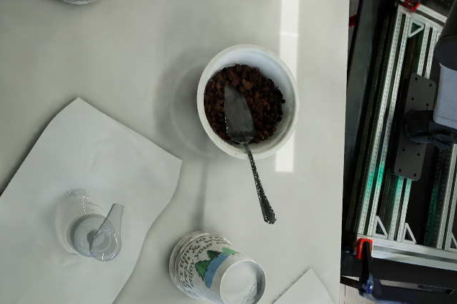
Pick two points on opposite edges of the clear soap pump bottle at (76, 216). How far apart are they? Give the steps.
Actual span ≈ 6.4 cm
Endpoints: (59, 241), (91, 196)
Apparent span = √((91 − 59)² + (241 − 196)²) = 55 px
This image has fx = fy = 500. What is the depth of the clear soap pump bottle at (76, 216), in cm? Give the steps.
Depth = focal length × actual span ÷ apparent span = 500 × 6.4 ÷ 55 = 58.2 cm
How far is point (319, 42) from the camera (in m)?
0.79
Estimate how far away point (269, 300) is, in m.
0.75
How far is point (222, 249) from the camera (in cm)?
61.3
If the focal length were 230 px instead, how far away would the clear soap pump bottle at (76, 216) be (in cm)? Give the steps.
Depth = focal length × actual span ÷ apparent span = 230 × 6.4 ÷ 55 = 26.8 cm
